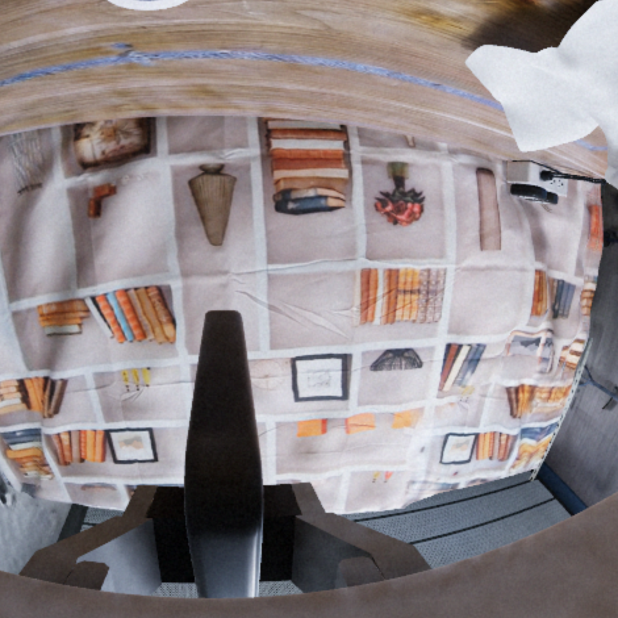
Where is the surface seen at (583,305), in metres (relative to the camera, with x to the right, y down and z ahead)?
(0.783, -0.020, 0.857)

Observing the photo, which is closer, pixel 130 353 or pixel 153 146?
pixel 153 146

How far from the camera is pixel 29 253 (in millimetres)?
530

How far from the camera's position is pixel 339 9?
8.21 inches

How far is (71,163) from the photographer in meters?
0.51

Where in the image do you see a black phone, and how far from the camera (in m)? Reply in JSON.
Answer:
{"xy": [211, 438], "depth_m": 0.052}

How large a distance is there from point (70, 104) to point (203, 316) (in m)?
0.41

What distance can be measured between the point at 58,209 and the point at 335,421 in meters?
0.68

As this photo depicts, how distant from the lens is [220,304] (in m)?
0.63

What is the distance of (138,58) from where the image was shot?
0.28 metres

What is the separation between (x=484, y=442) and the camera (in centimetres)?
86.5

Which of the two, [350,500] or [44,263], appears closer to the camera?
[44,263]

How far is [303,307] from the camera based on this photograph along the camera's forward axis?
2.161 feet

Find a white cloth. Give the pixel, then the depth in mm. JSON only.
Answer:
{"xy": [547, 95], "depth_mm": 226}

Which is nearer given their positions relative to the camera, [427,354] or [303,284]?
[303,284]

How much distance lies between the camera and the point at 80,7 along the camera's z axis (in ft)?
0.53

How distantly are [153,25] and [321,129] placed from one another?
405 millimetres

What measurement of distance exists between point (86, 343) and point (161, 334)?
0.486 feet

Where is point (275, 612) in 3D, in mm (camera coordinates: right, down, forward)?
(-2, 31, 29)
